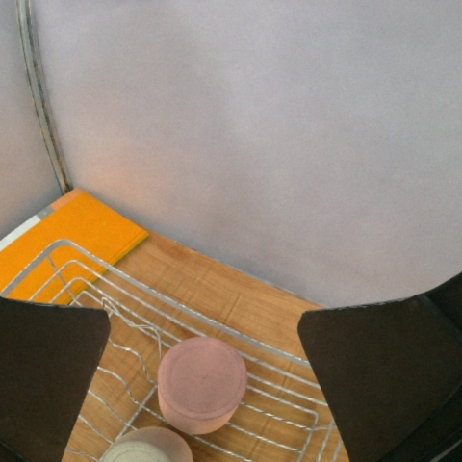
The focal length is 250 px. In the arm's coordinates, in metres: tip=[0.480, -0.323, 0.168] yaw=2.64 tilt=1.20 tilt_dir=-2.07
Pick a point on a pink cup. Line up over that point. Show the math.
Pink cup: pixel (218, 385)
Spot straight below the gripper: (201, 364)
Offset right in the image ≈ 0.011 m
Offset up in the image ≈ -0.016 m
Image right, in the arm's axes = (cos(yaw), sin(yaw)) = (cos(2.64), sin(2.64)) = (-0.877, 0.481)
Image up, in the arm's axes = (-sin(yaw), cos(yaw)) = (-0.481, -0.877)
Move = offset right × image right + offset up × image up = 0.011 × (-0.877, 0.481) + (-0.016) × (-0.481, -0.877) = (-0.002, 0.019) m
Goal = tip + move = (0.480, -0.323) + (-0.002, 0.019) = (0.478, -0.304) m
Distance to move = √((-0.002)² + 0.019²) = 0.019 m
Lined up already (within 0.02 m)? 0.019 < 0.02, so yes
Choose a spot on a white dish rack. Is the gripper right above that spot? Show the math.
White dish rack: pixel (40, 255)
Spot straight below the gripper: (201, 364)
Offset right in the image ≈ -0.197 m
Offset up in the image ≈ 0.126 m
Image right, in the arm's axes = (cos(yaw), sin(yaw)) = (cos(2.64), sin(2.64)) = (-0.877, 0.481)
Image up, in the arm's axes = (-sin(yaw), cos(yaw)) = (-0.481, -0.877)
Move = offset right × image right + offset up × image up = -0.197 × (-0.877, 0.481) + 0.126 × (-0.481, -0.877) = (0.112, -0.205) m
Goal = tip + move = (0.480, -0.323) + (0.112, -0.205) = (0.592, -0.528) m
Distance to move = √(0.112² + (-0.205)²) = 0.234 m
Lined up (within 0.02 m)? 0.234 ≥ 0.02, so no
